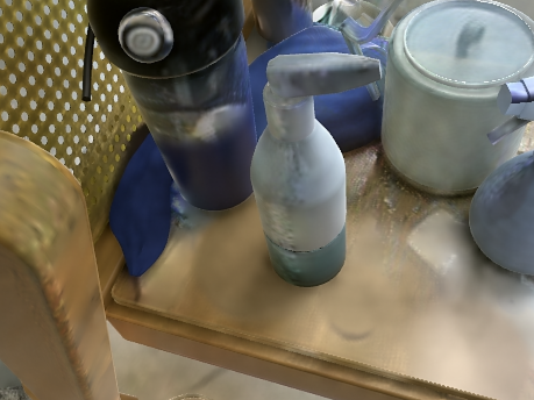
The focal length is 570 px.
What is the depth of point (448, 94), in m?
0.425
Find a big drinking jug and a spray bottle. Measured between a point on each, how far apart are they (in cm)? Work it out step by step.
Big drinking jug: at (191, 47), depth ~ 34.7 cm
Spray bottle: at (312, 190), depth ~ 36.7 cm
Difference across the image ~ 11.5 cm
Depth difference = 36.7 - 34.7 = 2.0 cm
Distance = sqrt(difference across the image**2 + depth difference**2) = sqrt(11.5**2 + 2.0**2) = 11.7 cm
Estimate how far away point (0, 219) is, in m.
0.142
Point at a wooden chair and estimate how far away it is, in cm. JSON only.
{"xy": [22, 288], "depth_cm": 16.9}
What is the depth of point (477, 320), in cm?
44.2
